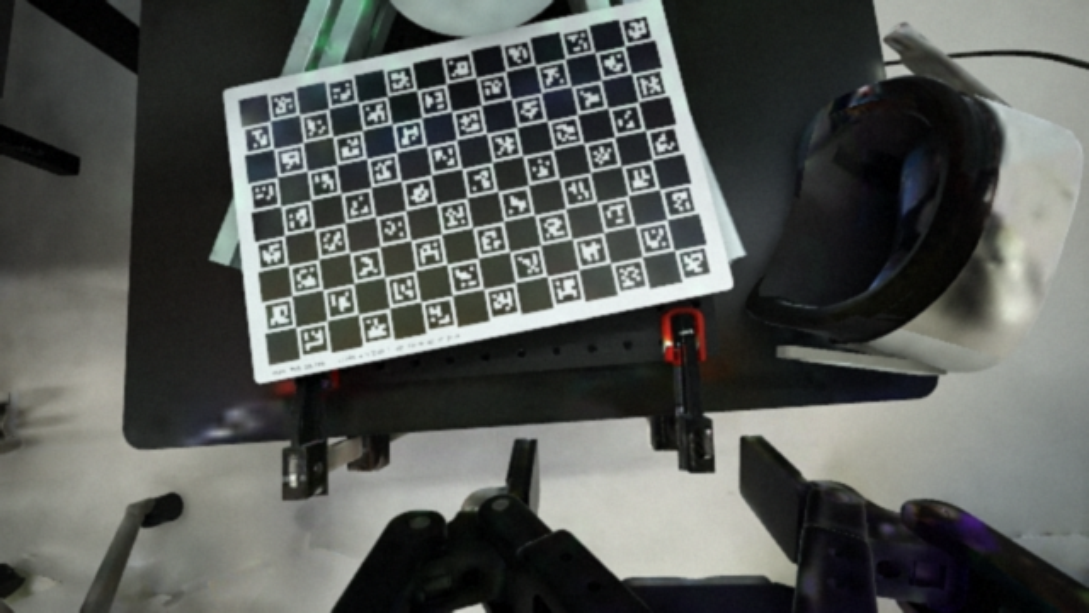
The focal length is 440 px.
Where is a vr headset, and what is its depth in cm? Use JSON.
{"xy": [953, 239], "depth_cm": 22.8}
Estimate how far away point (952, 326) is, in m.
0.23
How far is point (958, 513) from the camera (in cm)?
10.1
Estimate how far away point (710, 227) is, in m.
0.27
